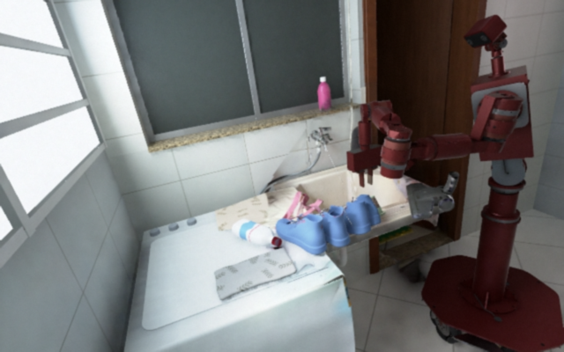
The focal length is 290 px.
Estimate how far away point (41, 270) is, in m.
0.59
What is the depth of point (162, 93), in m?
1.38
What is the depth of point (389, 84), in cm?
229.4
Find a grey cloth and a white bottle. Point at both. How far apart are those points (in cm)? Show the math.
Grey cloth: pixel (259, 274), depth ≈ 92.2 cm
White bottle: pixel (247, 226), depth ≈ 111.6 cm
Difference across the image ≈ 13.2 cm
Depth difference = 111.6 - 92.2 = 19.4 cm
Total distance = √(difference across the image² + depth difference²) = √(13.2² + 19.4²) = 23.5 cm
